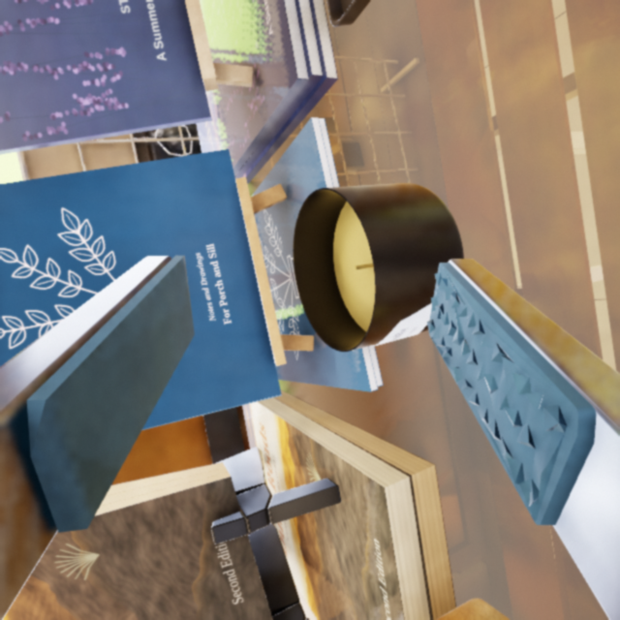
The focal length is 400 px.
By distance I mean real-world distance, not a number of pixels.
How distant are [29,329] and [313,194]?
0.173 meters

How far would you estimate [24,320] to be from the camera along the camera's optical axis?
0.217 meters

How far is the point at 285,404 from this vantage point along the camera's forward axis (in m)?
0.316

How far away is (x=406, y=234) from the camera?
13.8cm

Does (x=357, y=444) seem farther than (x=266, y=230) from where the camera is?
No

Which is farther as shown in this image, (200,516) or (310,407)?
(310,407)

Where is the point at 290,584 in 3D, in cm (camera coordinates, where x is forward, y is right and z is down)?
(28.7, -1.4, 19.5)

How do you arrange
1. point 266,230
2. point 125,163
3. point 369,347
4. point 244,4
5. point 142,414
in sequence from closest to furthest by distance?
1. point 142,414
2. point 369,347
3. point 244,4
4. point 266,230
5. point 125,163

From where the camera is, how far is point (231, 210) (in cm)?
22.9

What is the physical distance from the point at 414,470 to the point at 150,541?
0.149m

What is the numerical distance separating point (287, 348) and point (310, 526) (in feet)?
0.408

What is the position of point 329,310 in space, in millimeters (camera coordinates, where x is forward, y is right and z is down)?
(189, 9, 0)

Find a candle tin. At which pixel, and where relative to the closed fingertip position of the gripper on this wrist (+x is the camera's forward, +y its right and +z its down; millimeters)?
(361, 247), offset (78, 22, -24)

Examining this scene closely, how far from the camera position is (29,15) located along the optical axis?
215 mm

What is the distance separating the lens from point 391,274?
0.134m

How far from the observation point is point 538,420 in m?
0.050

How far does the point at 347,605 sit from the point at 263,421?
135 mm

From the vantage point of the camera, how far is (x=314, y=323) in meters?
0.183
